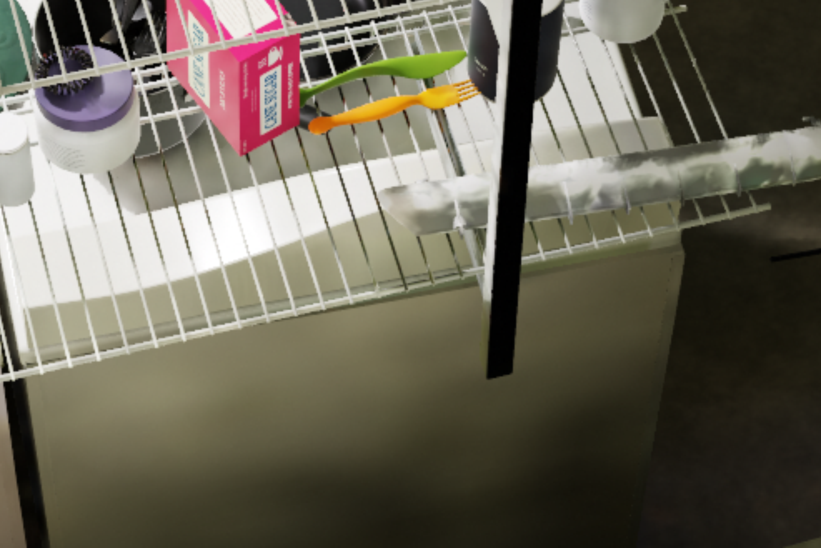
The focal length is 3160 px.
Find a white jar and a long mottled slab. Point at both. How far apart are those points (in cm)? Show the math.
White jar: at (124, 142), depth ~ 284.3 cm
Long mottled slab: at (710, 172), depth ~ 286.4 cm
Gap in the image plane ~ 53.0 cm
Depth gap = 286.4 - 284.3 = 2.1 cm
Straight-line distance = sqrt(gap in the image plane**2 + depth gap**2) = sqrt(53.0**2 + 2.1**2) = 53.0 cm
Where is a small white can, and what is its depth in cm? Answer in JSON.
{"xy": [10, 172], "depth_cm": 279.7}
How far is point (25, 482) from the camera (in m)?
4.065
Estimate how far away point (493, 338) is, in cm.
284.5
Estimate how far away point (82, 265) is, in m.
3.089
